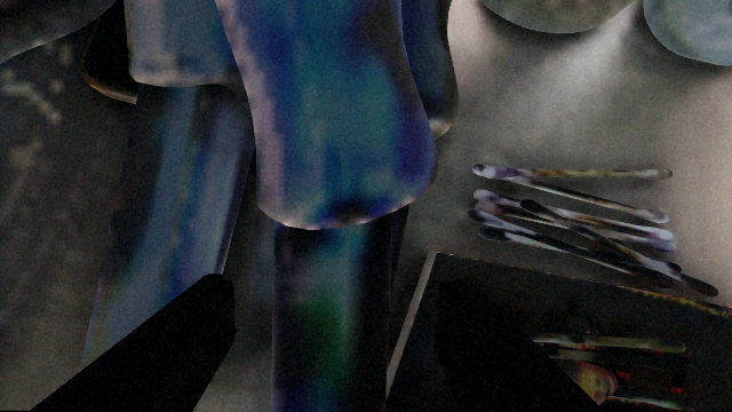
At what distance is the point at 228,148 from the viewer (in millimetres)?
79

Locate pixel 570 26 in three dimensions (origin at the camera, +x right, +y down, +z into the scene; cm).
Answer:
(7.9, -6.9, 11.6)

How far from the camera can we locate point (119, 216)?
70 millimetres

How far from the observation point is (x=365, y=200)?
0.146ft

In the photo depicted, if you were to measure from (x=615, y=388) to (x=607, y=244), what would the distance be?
44 mm

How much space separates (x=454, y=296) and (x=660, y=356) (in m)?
0.09

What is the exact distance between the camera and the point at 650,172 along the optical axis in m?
0.11

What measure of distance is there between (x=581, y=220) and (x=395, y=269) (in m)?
0.08

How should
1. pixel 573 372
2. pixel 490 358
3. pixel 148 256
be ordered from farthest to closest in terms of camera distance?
pixel 573 372, pixel 148 256, pixel 490 358

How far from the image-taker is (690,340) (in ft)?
0.32

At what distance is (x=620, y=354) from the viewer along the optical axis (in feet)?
0.31

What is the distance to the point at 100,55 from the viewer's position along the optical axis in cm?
9.6

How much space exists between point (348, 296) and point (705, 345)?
127mm

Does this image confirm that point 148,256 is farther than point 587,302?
No

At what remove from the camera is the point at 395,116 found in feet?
0.15

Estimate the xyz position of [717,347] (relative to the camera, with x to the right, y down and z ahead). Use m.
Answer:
(0.115, 0.046, 0.098)

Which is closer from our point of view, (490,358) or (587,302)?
(490,358)
